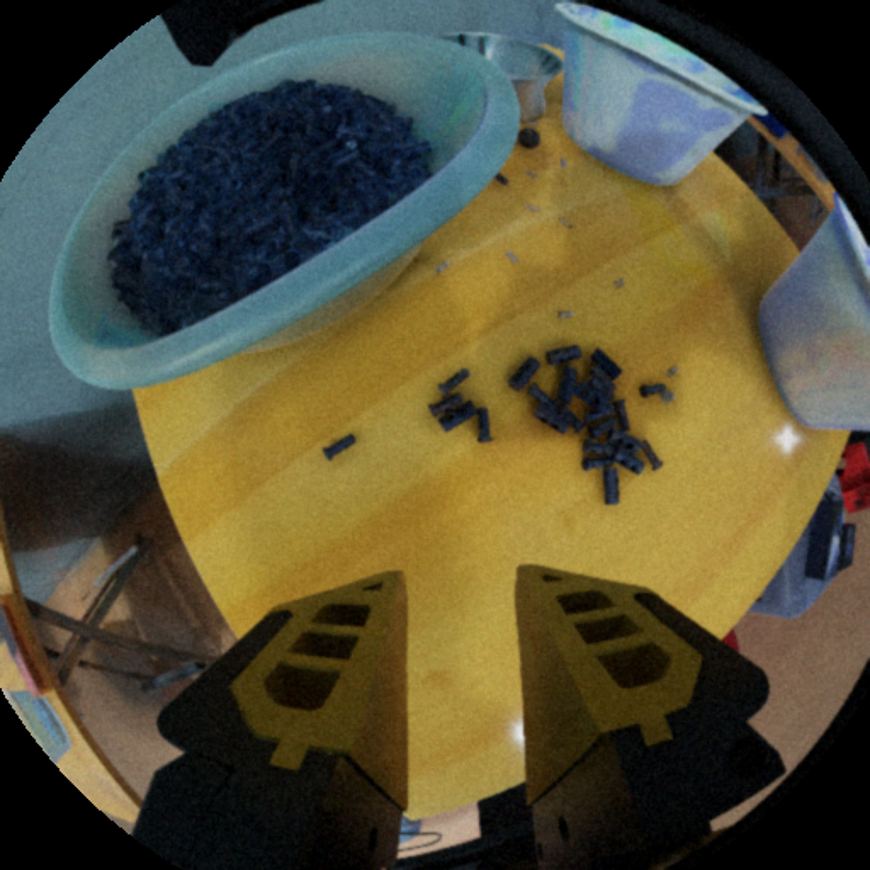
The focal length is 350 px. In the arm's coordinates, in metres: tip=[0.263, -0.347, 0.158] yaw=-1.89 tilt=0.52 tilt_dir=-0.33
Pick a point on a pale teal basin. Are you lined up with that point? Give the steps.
Pale teal basin: pixel (437, 79)
Going straight down, the gripper lands at: (455, 537)
Gap right in the picture ~ 0.004 m
Gap up in the picture ~ 0.262 m
Picture right, in the arm's axes = (cos(yaw), sin(yaw)) = (cos(-1.89), sin(-1.89)) = (-0.314, -0.949)
Picture up, in the arm's axes = (-sin(yaw), cos(yaw)) = (0.949, -0.314)
Move = gap right * picture right + gap up * picture up = 0.004 * (-0.314, -0.949) + 0.262 * (0.949, -0.314) = (0.247, -0.086) m
Target = tip + move = (0.263, -0.347) + (0.247, -0.086) = (0.510, -0.433) m
Length of the move = sqrt(0.247**2 + (-0.086)**2) = 0.262 m
Lined up (within 0.02 m)? 0.262 >= 0.02, so no
